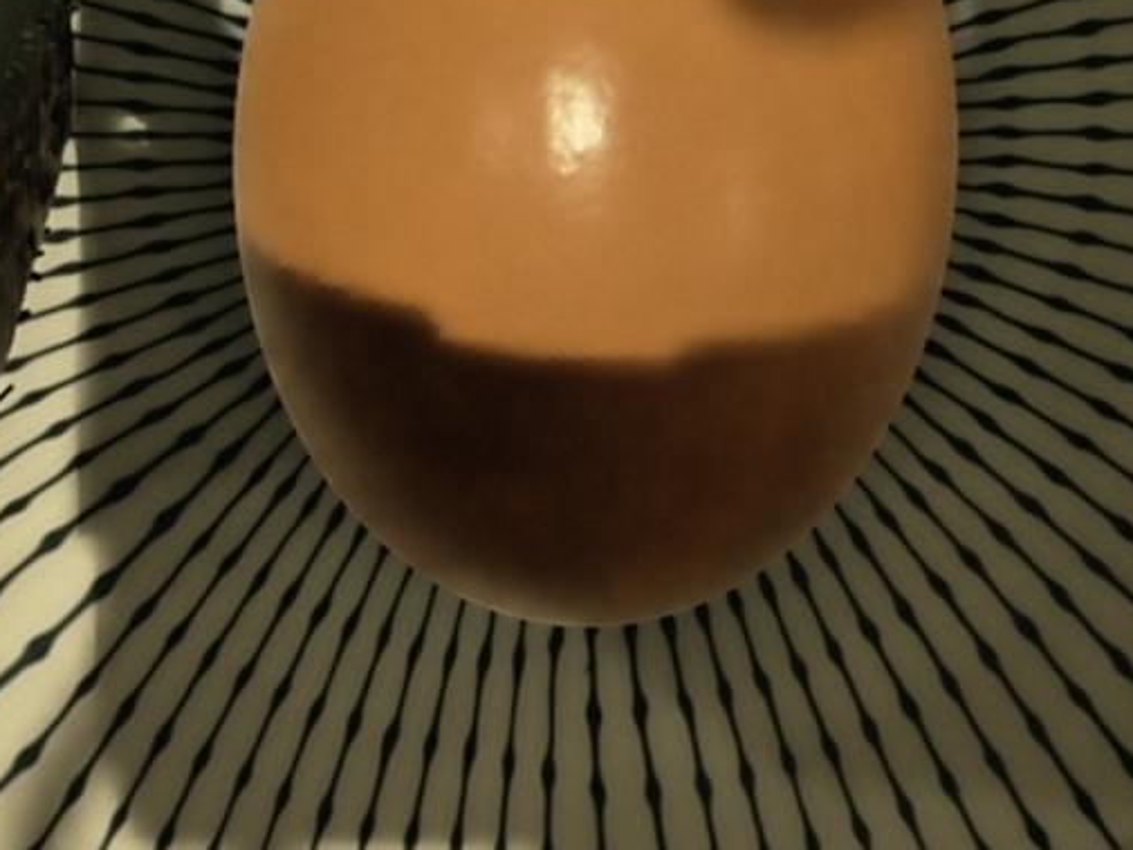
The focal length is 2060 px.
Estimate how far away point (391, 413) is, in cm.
11.1
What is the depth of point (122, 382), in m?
0.15
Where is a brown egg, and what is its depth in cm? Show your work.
Position in the image: (479, 21)
Edges: (233, 132), (958, 132)
Size in the image = 958 - 233 = 725 px
True size ≈ 3.9 cm
Depth = focal length * true size / size in the image = 2060 * 3.9 / 725 = 11.1 cm
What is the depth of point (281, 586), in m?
0.15
